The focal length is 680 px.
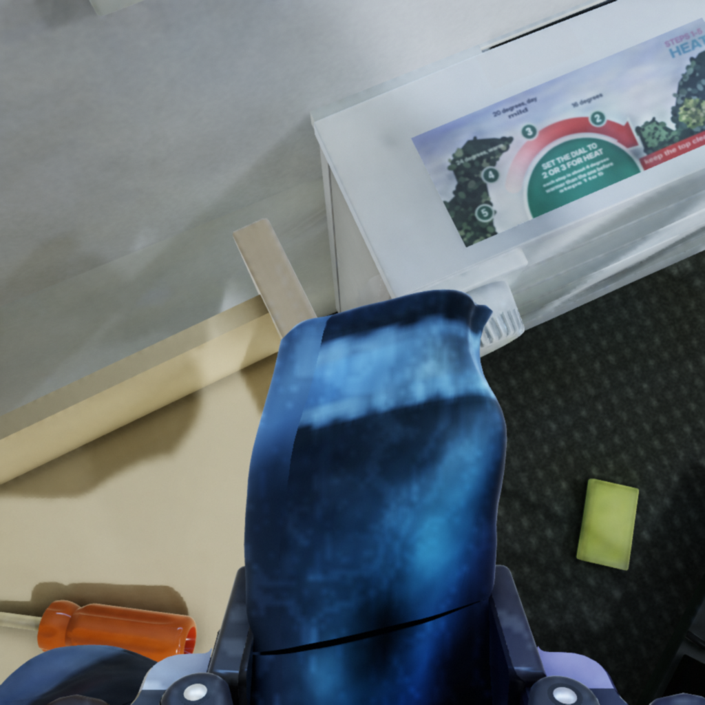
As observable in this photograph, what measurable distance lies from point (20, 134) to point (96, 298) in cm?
23.1

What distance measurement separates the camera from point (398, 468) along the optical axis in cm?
14.4

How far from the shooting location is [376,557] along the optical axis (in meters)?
0.131

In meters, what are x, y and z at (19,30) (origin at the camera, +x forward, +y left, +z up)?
(0.270, 0.133, 0.129)

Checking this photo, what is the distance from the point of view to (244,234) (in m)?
0.333

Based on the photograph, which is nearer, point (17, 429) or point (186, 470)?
point (17, 429)

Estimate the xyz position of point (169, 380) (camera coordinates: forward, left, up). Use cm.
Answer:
(38.4, 10.4, -1.6)

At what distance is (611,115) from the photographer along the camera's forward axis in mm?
414

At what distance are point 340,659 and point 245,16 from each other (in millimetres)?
293

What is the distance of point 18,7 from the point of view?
10.24 inches

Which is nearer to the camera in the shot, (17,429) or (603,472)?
(17,429)

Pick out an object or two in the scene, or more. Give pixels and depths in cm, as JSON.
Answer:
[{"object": "yellow sponge", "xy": [604, 522], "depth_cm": 94.2}]

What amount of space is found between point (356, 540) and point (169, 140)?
31.4cm

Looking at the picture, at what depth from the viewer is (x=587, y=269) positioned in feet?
1.927

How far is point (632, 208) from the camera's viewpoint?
1.423 ft

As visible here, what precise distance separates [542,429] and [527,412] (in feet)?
0.108

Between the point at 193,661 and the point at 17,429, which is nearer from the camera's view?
the point at 193,661

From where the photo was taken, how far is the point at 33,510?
1.389 feet
